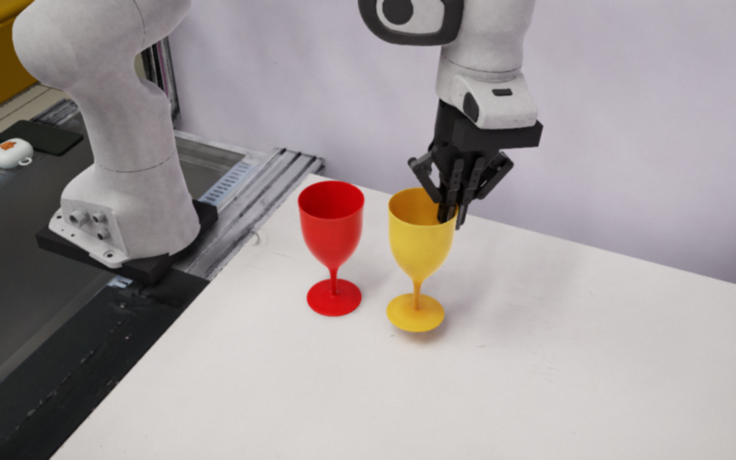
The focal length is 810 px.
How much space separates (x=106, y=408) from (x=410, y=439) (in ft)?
1.191

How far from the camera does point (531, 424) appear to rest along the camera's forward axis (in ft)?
3.086

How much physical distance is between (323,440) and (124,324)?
33.3 cm

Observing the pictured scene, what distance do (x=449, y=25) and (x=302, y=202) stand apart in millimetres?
325

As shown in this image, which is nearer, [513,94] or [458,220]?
[513,94]

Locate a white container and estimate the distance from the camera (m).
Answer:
(19, 154), 1.359 m

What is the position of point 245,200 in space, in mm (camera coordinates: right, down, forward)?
(-197, -47, 1297)

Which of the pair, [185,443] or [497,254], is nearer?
[185,443]

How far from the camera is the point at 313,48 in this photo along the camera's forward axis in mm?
1286

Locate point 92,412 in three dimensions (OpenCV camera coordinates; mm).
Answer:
(-326, 216, 953)

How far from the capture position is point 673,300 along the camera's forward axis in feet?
3.632

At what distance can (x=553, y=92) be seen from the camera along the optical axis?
1154 millimetres

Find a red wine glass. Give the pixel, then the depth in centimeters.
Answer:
[326, 220], 97.5 centimeters

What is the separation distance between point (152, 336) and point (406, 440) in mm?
368

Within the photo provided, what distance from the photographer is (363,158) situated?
1371mm

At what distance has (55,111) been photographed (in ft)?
5.003

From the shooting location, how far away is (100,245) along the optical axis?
1153 mm

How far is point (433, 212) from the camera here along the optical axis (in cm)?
100.0

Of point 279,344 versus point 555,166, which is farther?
point 555,166
